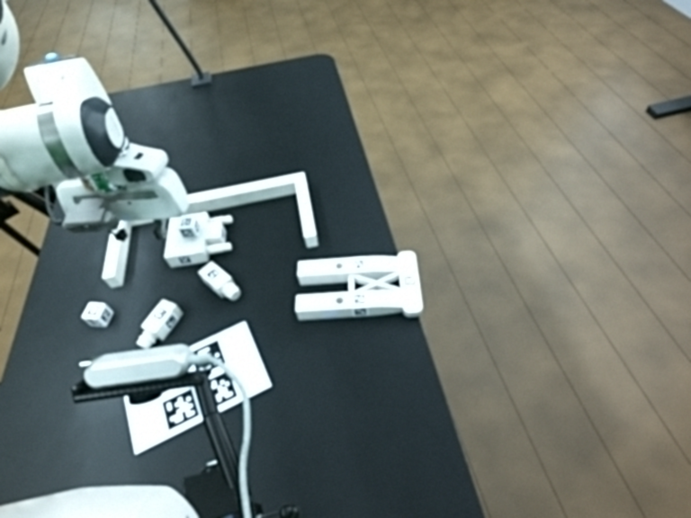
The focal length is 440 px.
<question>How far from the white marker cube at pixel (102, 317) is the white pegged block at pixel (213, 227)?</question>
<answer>9.6 inches</answer>
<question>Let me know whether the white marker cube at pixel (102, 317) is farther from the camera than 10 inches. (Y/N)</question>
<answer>Y</answer>
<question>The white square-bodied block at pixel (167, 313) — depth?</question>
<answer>29.2 inches</answer>
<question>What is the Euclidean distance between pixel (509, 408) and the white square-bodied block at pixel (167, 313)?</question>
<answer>41.6 inches</answer>
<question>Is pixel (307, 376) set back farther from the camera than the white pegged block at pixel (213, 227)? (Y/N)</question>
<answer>N</answer>
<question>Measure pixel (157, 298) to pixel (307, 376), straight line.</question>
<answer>12.7 inches</answer>
